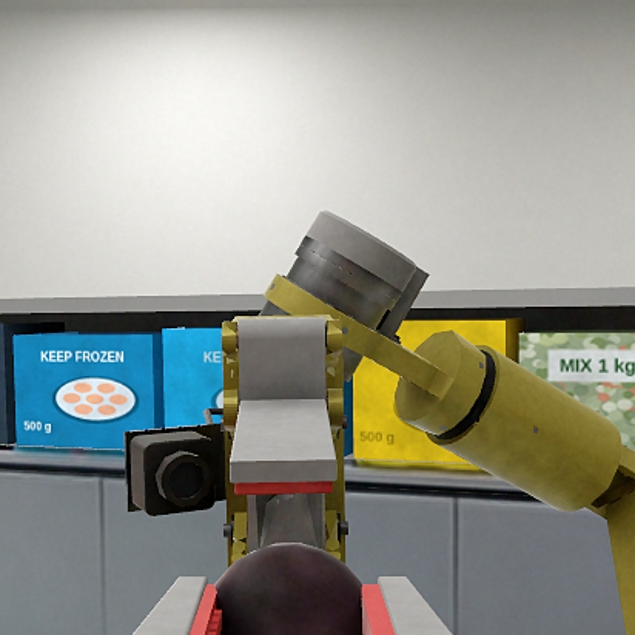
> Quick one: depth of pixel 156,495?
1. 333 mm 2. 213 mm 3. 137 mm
1.
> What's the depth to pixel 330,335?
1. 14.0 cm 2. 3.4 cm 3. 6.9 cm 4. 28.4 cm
4.
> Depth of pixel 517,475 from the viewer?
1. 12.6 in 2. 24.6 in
2.
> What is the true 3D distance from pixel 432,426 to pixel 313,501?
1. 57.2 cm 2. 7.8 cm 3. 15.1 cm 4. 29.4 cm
4.
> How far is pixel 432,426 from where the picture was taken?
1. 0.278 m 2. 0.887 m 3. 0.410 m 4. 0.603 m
4.
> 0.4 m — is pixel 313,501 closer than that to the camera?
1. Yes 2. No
1.
